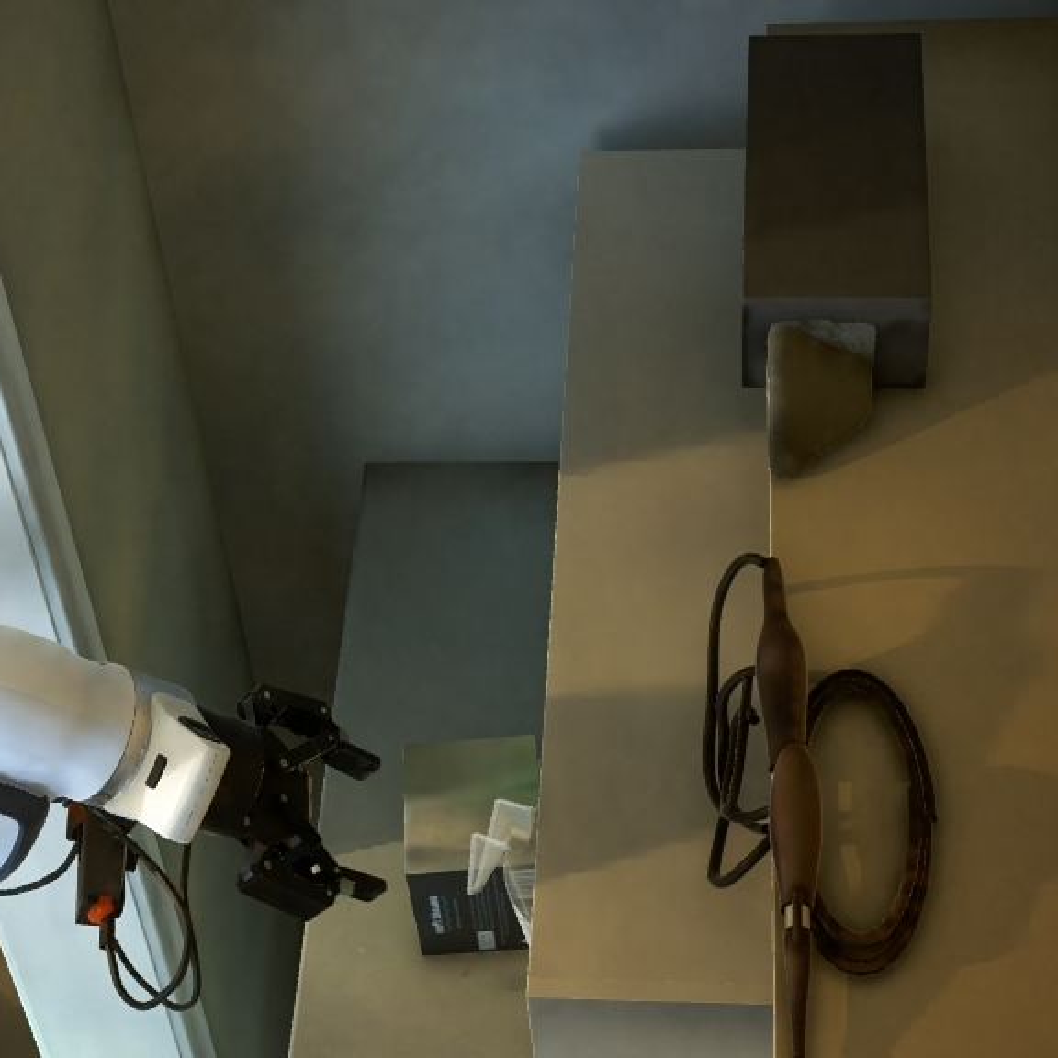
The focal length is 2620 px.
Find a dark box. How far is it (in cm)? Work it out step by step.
Location: (832, 259)
Opposite edges: (744, 211), (928, 211)
Span in pixels = 928 - 744 = 184 px
Physical span ≈ 11.8 cm
Distance from the camera = focal length · physical span / span in pixels = 2620 · 11.8 / 184 = 168.0 cm
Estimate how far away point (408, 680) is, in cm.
219.9
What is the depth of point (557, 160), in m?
2.082
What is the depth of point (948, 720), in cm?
152.5
